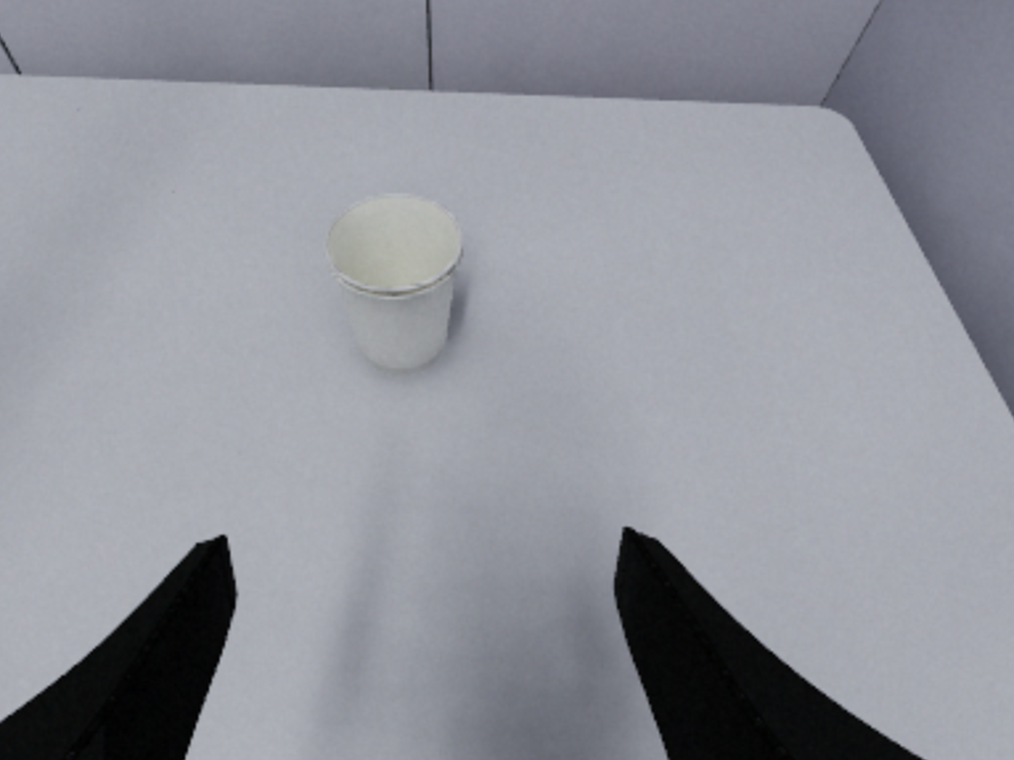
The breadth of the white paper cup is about 69 mm.
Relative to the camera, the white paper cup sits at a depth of 369 mm.
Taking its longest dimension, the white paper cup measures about 104 mm.
